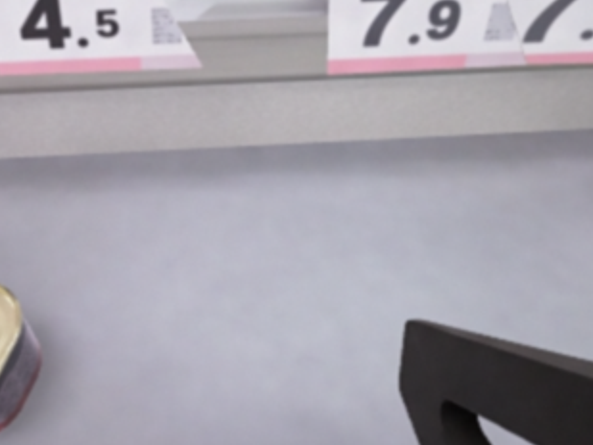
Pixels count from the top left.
1. what depth is the spot at column 403, row 384 at
~105 mm.
2. Give me the depth of the spot at column 534, row 399.
~72 mm.
3. Estimate how far from the lens the spot at column 530, row 374 is.
~72 mm.
